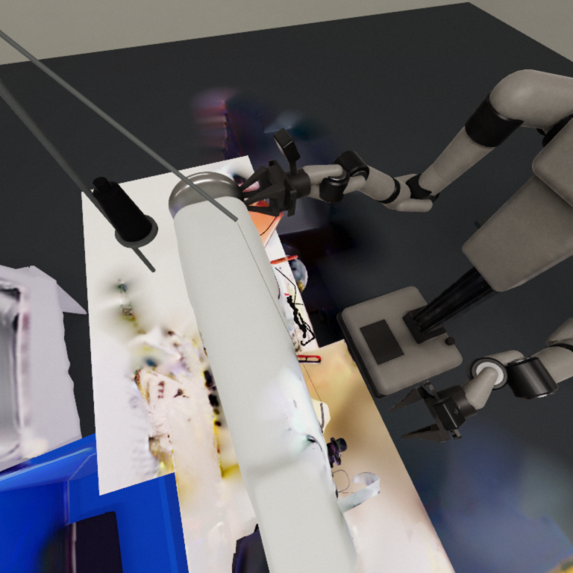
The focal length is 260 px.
Prompt: Estimate how far from the lens the surface at (380,346) is. (in cm)
Response: 132.3 centimetres

Prompt: If I'm looking through this camera, how far away is the white sewing machine at (242,336) (cm)?
Response: 32.4 centimetres

Prompt: Which is the far one, the surface at (233,415) or the thread cone at (136,225)?
Response: the thread cone at (136,225)

Prompt: Please tell me whether the surface at (459,304) or the surface at (569,157) is farther from the camera.
Response: the surface at (459,304)

Prompt: How far from the camera would you say the surface at (68,450) is (cm)?
Response: 83.8 centimetres

Prompt: I'd like the distance from the camera to the surface at (364,310). (in cm)
Response: 142.2 centimetres

Prompt: what depth is the surface at (48,348) at
(in cm)
Response: 111.7 centimetres

Prompt: The surface at (48,348) to the surface at (68,450), how far (cm)?
Response: 49.5 centimetres

